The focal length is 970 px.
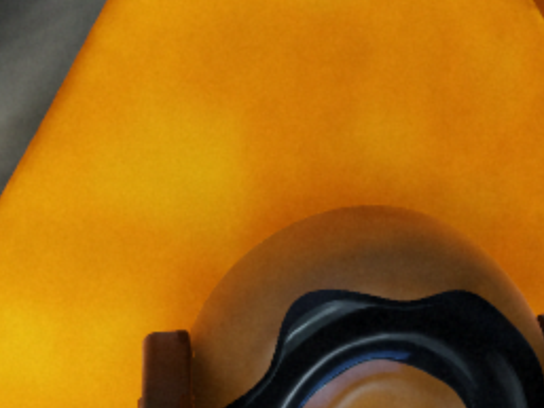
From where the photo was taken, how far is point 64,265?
0.18m

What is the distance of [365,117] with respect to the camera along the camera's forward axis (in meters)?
0.18

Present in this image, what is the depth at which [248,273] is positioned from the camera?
0.15 meters

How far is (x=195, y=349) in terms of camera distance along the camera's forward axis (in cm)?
15.3

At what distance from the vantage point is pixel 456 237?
153 millimetres

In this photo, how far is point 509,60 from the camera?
0.18 metres

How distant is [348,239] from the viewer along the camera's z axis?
0.482 ft

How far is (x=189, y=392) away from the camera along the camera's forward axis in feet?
0.45

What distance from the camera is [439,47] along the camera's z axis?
0.18 m
